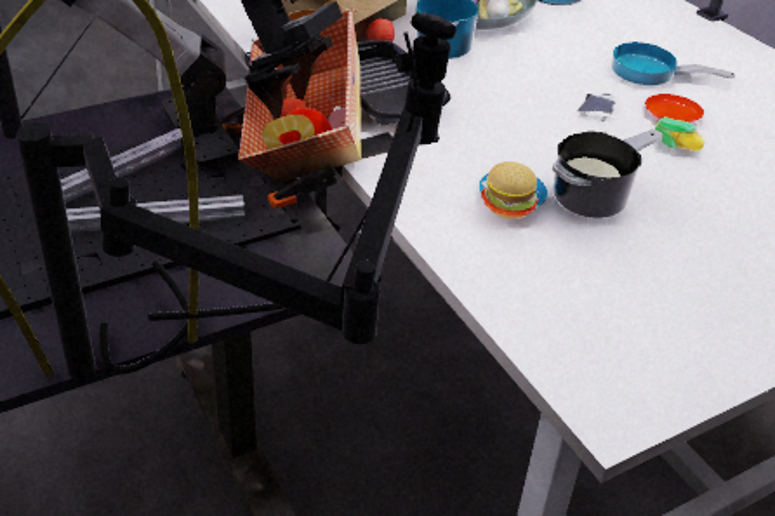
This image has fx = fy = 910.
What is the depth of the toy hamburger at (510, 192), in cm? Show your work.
Physical size ~ 7.9 cm
Edges: (510, 162), (510, 218)
Size in pixels = 218 - 162 = 56 px
Distance from the camera = focal length * physical size / size in pixels = 910 * 7.9 / 56 = 128.4 cm
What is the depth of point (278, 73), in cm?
136.2
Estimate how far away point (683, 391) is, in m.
1.05
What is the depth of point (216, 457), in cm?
186.5
